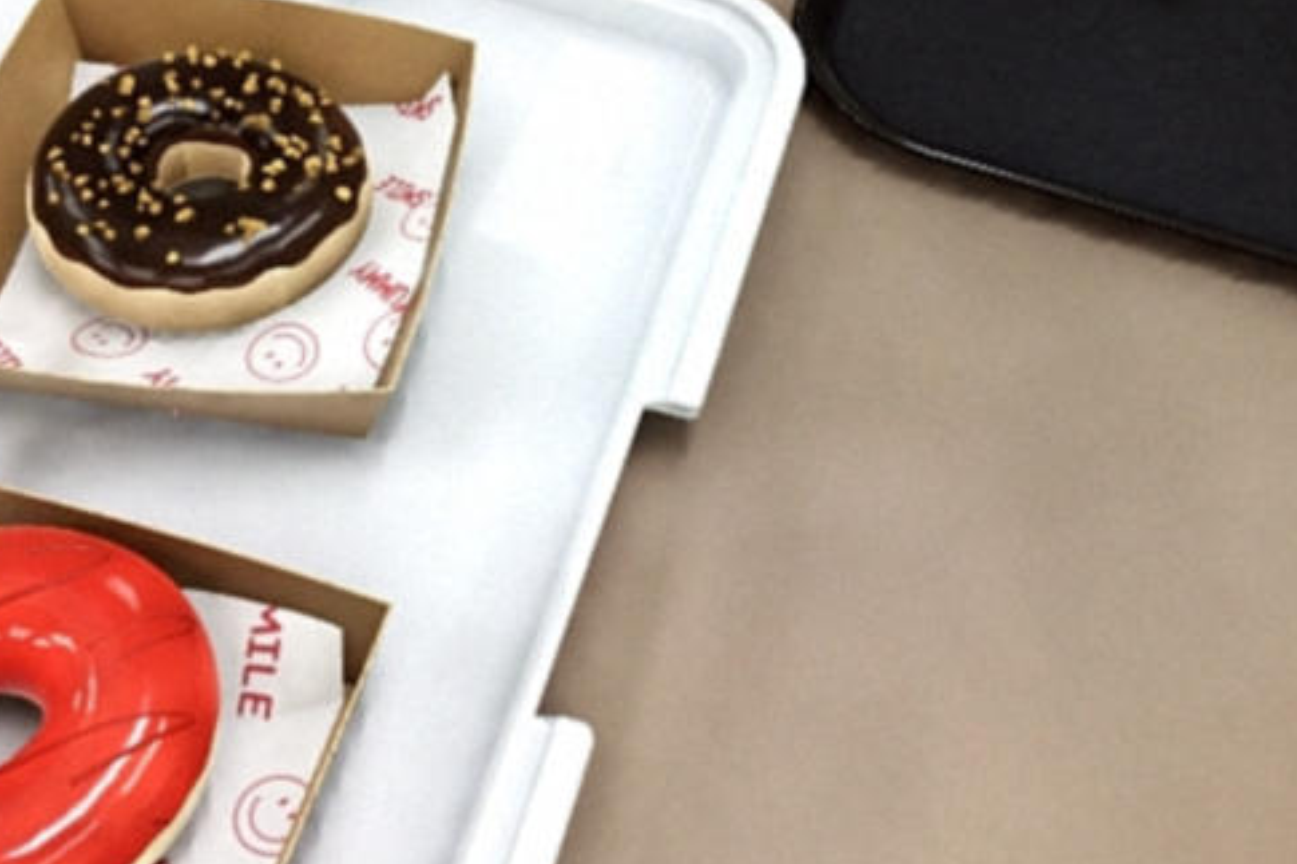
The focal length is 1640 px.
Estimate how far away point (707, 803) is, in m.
0.399
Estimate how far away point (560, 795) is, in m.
0.368
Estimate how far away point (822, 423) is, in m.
0.481
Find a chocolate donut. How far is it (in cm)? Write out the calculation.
Pixel: (303, 169)
Edges: (37, 245), (360, 138)
Size in the image = sqrt((360 - 37)^2 + (245 - 138)^2) = 340 px
Physical size ≈ 9.1 cm
Depth = focal length * physical size / size in the image = 1640 * 9.1 / 340 = 43.9 cm
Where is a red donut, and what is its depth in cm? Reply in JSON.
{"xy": [151, 707], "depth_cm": 34.7}
